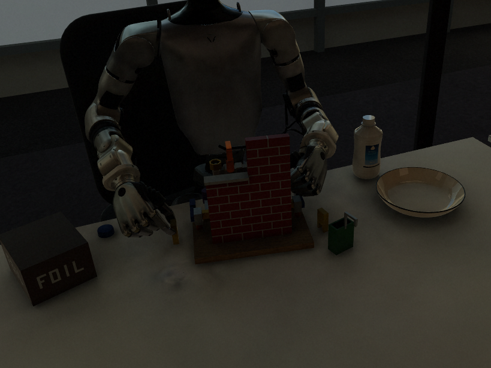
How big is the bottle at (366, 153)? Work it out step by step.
Real span ~ 14.6 cm
Opposite edges: (365, 179), (369, 115)
Apparent span = sqrt((369 - 365)**2 + (179 - 115)**2) = 64 px
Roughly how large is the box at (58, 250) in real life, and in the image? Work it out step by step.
Real span ~ 13.7 cm
Opposite edges: (12, 272), (84, 238)
Apparent span = sqrt((84 - 12)**2 + (272 - 238)**2) = 80 px
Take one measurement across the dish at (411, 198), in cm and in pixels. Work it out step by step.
Real span ~ 18.1 cm
Opposite edges: (377, 192), (465, 192)
Apparent span = 465 - 377 = 88 px
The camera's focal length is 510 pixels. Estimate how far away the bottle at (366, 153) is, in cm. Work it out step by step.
Depth = focal length * real span / apparent span = 510 * 14.6 / 64 = 116.3 cm
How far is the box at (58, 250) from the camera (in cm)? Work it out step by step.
Depth = focal length * real span / apparent span = 510 * 13.7 / 80 = 87.3 cm
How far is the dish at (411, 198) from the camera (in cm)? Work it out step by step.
Depth = focal length * real span / apparent span = 510 * 18.1 / 88 = 104.9 cm
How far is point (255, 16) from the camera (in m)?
1.063
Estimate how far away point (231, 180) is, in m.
0.879
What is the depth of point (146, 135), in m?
1.373
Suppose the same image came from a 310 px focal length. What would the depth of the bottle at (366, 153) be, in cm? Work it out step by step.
Depth = focal length * real span / apparent span = 310 * 14.6 / 64 = 70.7 cm
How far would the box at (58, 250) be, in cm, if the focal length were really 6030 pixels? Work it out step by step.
Depth = focal length * real span / apparent span = 6030 * 13.7 / 80 = 1032.6 cm
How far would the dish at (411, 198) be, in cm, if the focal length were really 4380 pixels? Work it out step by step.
Depth = focal length * real span / apparent span = 4380 * 18.1 / 88 = 900.9 cm
